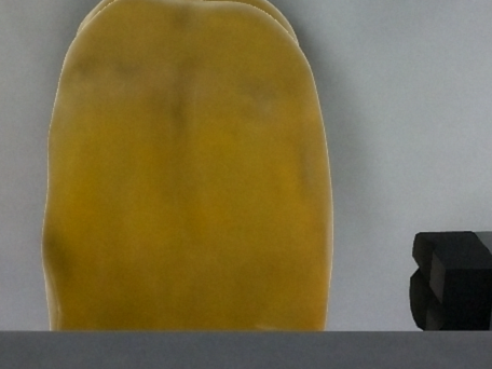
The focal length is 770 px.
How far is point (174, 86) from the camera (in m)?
0.152
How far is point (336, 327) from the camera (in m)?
0.248
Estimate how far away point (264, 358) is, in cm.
8.4
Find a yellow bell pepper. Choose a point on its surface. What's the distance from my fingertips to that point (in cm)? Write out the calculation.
Where the fingertips would meet: at (202, 263), depth: about 14.5 cm
Yellow bell pepper: at (232, 242), depth: about 15.6 cm
Ahead = object depth - fingertip depth = 15.6 - 14.5 = 1.1 cm
Right of the fingertips: about 0.6 cm
Down from the fingertips: about -0.2 cm
Distance = sqrt(ahead^2 + right^2 + down^2) = sqrt(1.1^2 + 0.6^2 + (-0.2)^2) = 1.3 cm
